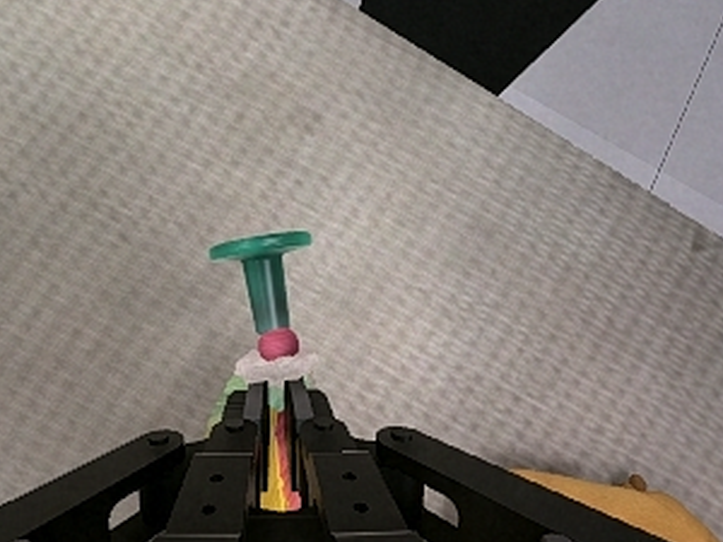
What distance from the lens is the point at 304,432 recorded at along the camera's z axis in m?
0.106

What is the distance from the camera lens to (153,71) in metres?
0.224

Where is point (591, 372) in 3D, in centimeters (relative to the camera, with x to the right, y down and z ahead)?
(11.6, 5.6, 26.6)

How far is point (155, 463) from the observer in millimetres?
87

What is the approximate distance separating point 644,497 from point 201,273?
22.0 centimetres

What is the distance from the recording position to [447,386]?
0.241 metres

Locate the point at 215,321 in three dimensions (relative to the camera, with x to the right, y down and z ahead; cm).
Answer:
(-7.5, 2.6, 21.0)

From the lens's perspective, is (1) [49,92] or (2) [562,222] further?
(2) [562,222]

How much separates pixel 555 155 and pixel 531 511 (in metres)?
0.238

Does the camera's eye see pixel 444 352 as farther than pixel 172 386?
Yes

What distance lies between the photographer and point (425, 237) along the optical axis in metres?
0.253

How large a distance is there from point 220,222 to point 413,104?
126 millimetres

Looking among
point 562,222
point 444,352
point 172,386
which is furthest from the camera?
point 562,222

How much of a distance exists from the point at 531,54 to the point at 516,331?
23.1 cm

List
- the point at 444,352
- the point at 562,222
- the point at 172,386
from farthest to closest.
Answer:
1. the point at 562,222
2. the point at 444,352
3. the point at 172,386

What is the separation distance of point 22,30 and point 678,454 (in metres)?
0.412

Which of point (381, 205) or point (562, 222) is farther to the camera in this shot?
point (562, 222)

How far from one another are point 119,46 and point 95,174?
0.072 meters

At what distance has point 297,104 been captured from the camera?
245mm

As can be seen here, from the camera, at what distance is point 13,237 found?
187mm

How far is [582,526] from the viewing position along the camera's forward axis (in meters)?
0.082

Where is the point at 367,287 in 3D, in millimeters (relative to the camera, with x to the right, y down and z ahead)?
(-1, 10, 238)

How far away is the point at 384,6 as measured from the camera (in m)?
0.389
